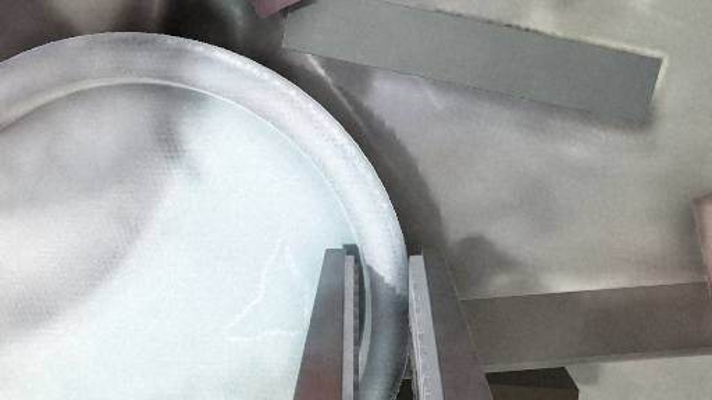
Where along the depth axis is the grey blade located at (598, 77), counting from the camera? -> 18.5 centimeters.
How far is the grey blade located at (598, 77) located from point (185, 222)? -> 11.3 centimeters.
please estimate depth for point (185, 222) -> 17.5 centimeters.
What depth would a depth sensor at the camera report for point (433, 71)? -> 18.4 centimeters.
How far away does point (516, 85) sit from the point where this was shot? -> 18.5 centimeters.
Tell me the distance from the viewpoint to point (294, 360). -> 18.1 centimeters.
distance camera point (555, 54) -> 18.3 centimeters.
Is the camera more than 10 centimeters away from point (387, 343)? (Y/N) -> Y.
